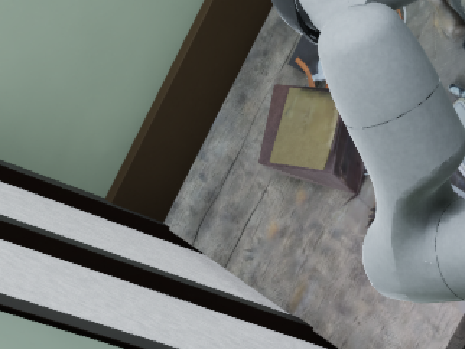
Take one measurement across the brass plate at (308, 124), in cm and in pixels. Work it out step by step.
True span ~ 10.8 cm
Edges: (298, 165), (316, 90)
Span in the image = sqrt((316 - 298)**2 + (165 - 90)**2) = 77 px
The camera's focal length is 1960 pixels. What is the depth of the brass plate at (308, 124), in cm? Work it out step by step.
Depth = focal length * true span / span in the image = 1960 * 10.8 / 77 = 274.9 cm
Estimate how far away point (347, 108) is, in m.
2.021
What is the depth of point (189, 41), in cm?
289.7
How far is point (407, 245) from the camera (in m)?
2.090
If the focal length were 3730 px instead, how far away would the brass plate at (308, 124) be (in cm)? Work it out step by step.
Depth = focal length * true span / span in the image = 3730 * 10.8 / 77 = 523.2 cm
